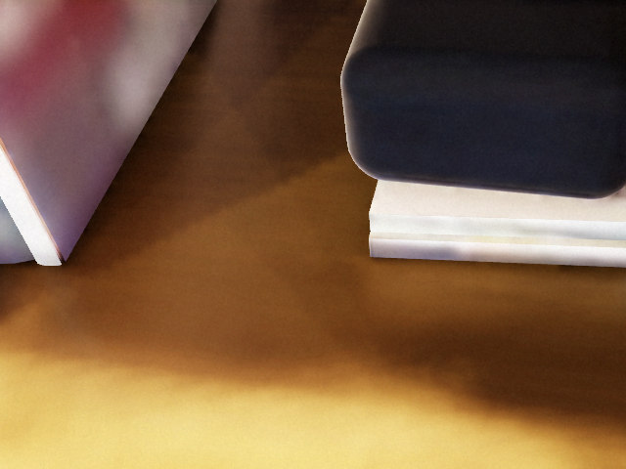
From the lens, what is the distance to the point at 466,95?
0.887 ft

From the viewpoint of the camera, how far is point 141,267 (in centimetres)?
31.8

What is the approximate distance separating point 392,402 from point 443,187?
75 mm

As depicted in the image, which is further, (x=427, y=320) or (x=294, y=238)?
(x=294, y=238)

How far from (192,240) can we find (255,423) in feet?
0.262

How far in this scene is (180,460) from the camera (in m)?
0.263

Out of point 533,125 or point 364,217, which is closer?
point 533,125

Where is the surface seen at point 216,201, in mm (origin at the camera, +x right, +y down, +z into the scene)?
(-34, -12, 337)

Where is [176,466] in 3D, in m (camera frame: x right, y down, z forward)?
(-0.038, 0.064, 0.262)

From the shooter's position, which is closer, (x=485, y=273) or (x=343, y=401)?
(x=343, y=401)

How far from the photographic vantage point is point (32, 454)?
0.885 ft

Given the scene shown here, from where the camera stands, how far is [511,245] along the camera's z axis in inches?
11.65

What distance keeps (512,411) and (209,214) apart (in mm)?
128

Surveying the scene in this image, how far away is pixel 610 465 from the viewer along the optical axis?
9.77 inches

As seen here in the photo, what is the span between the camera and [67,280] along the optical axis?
12.50 inches

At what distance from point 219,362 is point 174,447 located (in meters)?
0.031

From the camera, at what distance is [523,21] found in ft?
0.917
